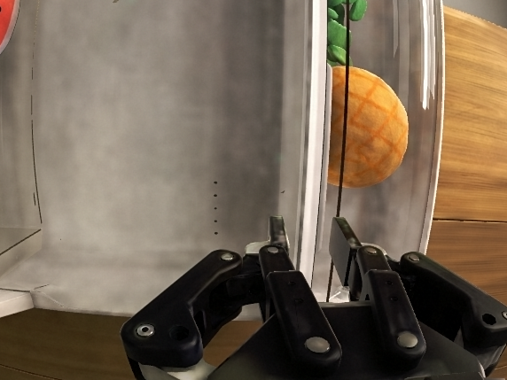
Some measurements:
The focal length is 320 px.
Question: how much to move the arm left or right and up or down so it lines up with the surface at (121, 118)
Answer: 16.0 centimeters to the left, 5.4 centimeters up

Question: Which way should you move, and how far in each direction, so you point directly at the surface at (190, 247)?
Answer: 9.6 centimeters to the left, 8.2 centimeters down

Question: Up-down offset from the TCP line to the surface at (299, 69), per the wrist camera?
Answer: 9.0 centimeters up

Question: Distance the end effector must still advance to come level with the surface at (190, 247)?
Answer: 13.4 centimeters

